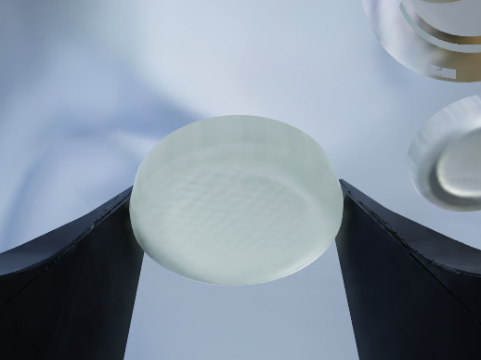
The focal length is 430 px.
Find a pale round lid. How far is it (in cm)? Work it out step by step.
Location: (260, 187)
Edge pixels: (130, 200), (343, 200)
Size in pixels = 343 - 130 = 213 px
Physical size ~ 6.0 cm
Distance = focal length * physical size / size in pixels = 430 * 6.0 / 213 = 12.1 cm
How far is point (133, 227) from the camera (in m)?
0.128
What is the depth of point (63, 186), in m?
0.218
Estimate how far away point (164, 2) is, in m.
0.177
